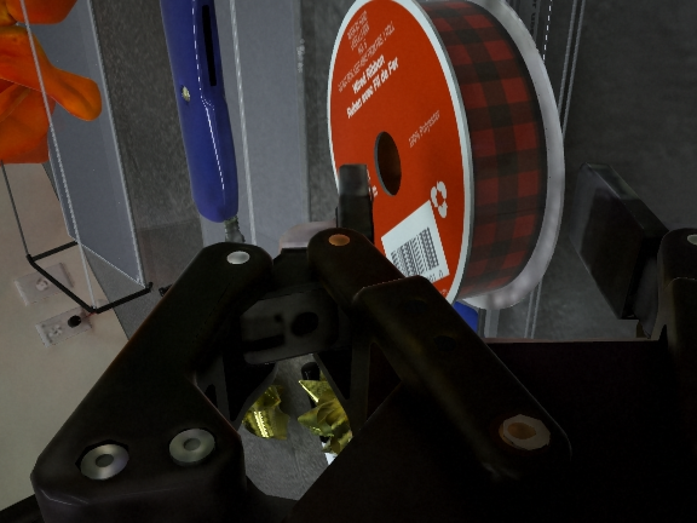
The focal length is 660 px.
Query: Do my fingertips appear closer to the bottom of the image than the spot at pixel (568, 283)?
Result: No.
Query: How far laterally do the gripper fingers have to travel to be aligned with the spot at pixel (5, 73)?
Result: 160 mm left.
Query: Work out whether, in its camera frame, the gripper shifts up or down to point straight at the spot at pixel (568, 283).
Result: Down.
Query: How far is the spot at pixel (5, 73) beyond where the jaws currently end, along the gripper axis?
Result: About 98 mm.
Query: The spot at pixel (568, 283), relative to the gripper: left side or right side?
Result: Right.
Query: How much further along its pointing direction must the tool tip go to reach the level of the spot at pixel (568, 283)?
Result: About 39 mm.
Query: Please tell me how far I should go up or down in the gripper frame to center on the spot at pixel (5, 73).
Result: 6 mm up.
